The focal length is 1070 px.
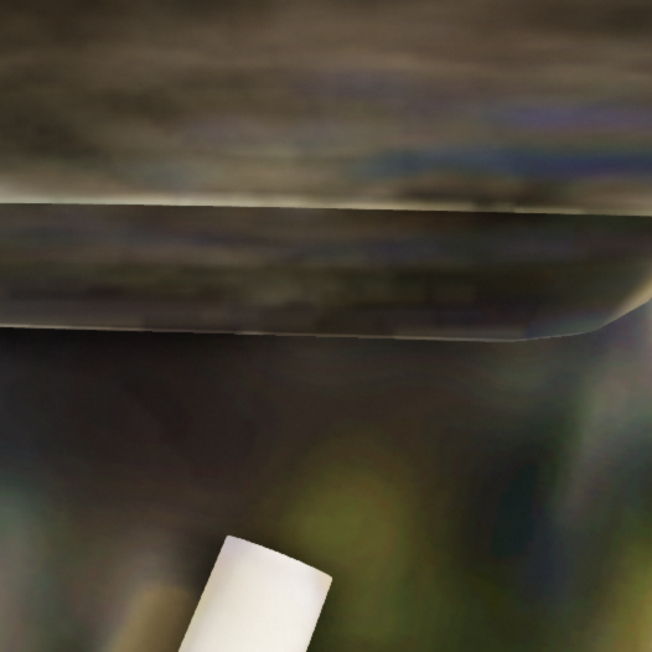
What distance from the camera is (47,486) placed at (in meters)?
0.149

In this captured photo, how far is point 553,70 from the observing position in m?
0.071

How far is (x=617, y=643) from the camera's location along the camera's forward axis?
0.144 metres

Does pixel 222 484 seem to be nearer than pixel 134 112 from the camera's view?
No

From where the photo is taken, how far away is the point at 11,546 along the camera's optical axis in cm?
14.6

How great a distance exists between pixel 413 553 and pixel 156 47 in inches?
3.74

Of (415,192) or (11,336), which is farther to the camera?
(11,336)

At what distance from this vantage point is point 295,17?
66mm

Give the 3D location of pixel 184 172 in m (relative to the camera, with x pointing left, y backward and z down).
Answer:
(0.011, -0.086, -0.012)

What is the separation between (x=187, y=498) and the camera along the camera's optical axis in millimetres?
149

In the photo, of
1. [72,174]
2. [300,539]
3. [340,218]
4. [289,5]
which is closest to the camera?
[289,5]

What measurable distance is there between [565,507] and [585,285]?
0.129 feet

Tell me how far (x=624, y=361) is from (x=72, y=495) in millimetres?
81

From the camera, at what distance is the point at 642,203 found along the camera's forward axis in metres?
0.091

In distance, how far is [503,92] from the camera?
0.074 metres

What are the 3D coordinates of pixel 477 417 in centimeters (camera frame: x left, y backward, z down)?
(-2.2, -15.3, 1.3)

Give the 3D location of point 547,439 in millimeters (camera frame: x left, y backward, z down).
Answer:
(-31, -153, 16)

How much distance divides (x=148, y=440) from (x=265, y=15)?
95 millimetres

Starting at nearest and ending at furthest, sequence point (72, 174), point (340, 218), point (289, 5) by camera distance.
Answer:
point (289, 5), point (72, 174), point (340, 218)

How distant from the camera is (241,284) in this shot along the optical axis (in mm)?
124

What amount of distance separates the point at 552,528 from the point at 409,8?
0.327 feet

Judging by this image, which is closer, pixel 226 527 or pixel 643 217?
pixel 643 217
